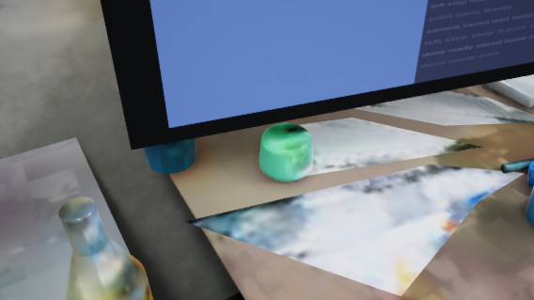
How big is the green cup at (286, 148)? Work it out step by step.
Actual span ~ 7.9 cm
Endpoints: (286, 123), (286, 181)
Apparent span = 181 - 123 = 58 px
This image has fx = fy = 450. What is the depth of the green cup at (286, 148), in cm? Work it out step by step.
Distance from the camera = focal length * actual span / apparent span = 450 * 7.9 / 58 = 61.3 cm
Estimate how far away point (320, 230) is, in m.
0.529
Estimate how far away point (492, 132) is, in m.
0.698
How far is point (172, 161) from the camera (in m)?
0.584
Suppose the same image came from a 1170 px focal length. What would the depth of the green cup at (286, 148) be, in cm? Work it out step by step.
Distance from the camera = focal length * actual span / apparent span = 1170 * 7.9 / 58 = 159.4 cm
